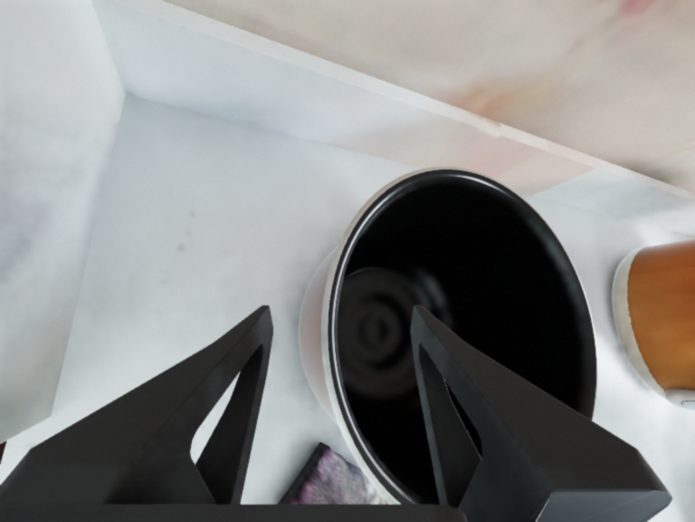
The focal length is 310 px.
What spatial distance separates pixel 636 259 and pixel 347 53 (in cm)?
56.2

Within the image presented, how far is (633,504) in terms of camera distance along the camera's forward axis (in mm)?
47

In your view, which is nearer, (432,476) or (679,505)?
(432,476)

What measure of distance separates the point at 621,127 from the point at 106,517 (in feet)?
1.79

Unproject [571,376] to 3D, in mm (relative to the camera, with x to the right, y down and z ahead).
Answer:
(172, 89, 236)

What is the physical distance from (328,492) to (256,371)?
0.21 meters

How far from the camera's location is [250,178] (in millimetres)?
308

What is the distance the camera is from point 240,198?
0.30 meters

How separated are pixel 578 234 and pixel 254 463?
22.66 inches

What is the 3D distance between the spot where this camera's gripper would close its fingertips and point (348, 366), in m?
0.20

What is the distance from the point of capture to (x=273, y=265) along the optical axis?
0.982ft

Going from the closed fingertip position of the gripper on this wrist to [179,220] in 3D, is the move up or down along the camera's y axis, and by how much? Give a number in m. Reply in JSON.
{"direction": "up", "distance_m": 0.059}

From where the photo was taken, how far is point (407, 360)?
333 millimetres

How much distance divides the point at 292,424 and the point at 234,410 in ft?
0.66

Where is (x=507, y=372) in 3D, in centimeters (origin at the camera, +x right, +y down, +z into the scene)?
(3.8, 2.6, 7.3)

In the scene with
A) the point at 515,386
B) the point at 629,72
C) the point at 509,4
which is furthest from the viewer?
the point at 629,72

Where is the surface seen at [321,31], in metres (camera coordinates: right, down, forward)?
(-0.022, -0.195, 0.260)

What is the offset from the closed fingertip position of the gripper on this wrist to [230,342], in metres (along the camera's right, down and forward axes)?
(-0.031, 0.001, -0.036)

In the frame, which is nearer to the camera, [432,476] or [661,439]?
[432,476]

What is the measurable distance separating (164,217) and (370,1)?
0.24m

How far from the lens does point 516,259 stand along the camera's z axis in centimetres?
27.1

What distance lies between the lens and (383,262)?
0.34 meters

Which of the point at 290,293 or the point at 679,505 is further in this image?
the point at 679,505

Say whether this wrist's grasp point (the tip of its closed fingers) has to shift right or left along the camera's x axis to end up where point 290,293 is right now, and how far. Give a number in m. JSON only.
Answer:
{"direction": "left", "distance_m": 0.053}

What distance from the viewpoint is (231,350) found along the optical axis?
0.08m

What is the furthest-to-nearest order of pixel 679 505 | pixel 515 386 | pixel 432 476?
pixel 679 505 > pixel 432 476 > pixel 515 386

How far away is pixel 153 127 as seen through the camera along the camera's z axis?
0.28 m
